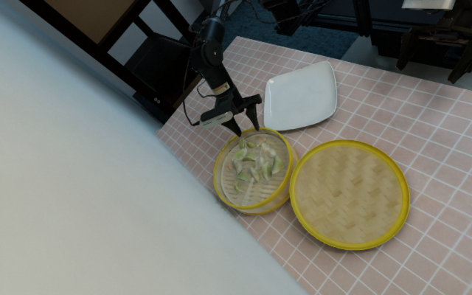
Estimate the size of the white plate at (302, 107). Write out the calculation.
Physical span ~ 23.8 cm
Opposite edges: (264, 110), (336, 86)
Apparent span = sqrt((336 - 264)**2 + (110 - 86)**2) = 76 px
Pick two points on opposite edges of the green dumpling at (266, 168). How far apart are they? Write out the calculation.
Physical span ~ 5.5 cm
Opposite edges: (266, 161), (266, 180)
Apparent span = 180 - 161 = 19 px
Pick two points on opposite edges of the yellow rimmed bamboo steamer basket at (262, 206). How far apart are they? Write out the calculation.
Physical span ~ 26.3 cm
Opposite edges: (244, 213), (265, 127)
Apparent span = sqrt((265 - 244)**2 + (213 - 127)**2) = 89 px
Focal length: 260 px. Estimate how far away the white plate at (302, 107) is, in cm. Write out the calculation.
Distance from the camera = focal length * physical span / apparent span = 260 * 23.8 / 76 = 81.4 cm
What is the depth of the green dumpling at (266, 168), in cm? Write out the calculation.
Distance from the camera = focal length * physical span / apparent span = 260 * 5.5 / 19 = 75.3 cm
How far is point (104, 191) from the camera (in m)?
0.321
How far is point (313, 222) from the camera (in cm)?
60.9
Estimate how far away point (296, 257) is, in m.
0.638
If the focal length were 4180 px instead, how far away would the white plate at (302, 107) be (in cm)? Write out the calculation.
Distance from the camera = focal length * physical span / apparent span = 4180 * 23.8 / 76 = 1309.0 cm
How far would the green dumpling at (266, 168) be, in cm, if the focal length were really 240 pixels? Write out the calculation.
Distance from the camera = focal length * physical span / apparent span = 240 * 5.5 / 19 = 69.5 cm
